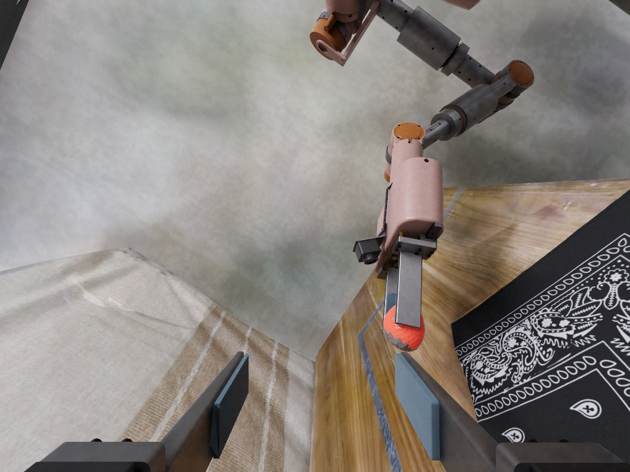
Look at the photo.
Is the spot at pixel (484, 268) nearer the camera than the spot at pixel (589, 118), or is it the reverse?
spot at pixel (484, 268)
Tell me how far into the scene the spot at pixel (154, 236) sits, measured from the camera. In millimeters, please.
1012
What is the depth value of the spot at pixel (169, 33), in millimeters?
911
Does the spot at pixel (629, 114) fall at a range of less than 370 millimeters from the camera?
No
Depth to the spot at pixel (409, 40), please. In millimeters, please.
539
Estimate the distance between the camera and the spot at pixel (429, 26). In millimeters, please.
516
